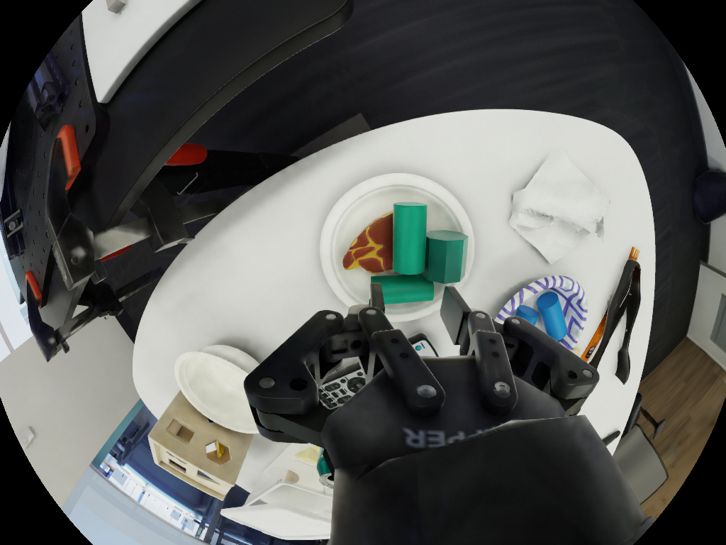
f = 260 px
Prompt: What is the distance between the camera and the crumpled white tissue at (578, 204)? Answer in a sentence.
Response: Its depth is about 20.4 centimetres.

Prompt: what move, relative to the hand itself, reaches the wooden shape sorter box at (182, 422)
Answer in a sentence.
Response: Move 29.6 centimetres left, 22.9 centimetres down and 2.6 centimetres forward.

Prompt: Does pixel (374, 259) appear on the right-hand side relative to the gripper? Write 1 for yes and 0 for no.
Response: 0

Prompt: What is the vertical displacement of the green roller at (406, 258) from the gripper axis in the gripper frame? Tell me briefly.
Response: About 0.7 centimetres up.

Prompt: Is the green block at (449, 250) positioned less than 5 centimetres from the arm's fingertips? Write 1 for yes and 0 for no.
Response: 0

Prompt: Along the gripper's forward direction, how far do the fingertips have left to the green roller at (406, 258)? Tell me briefly.
Response: About 5.9 centimetres.

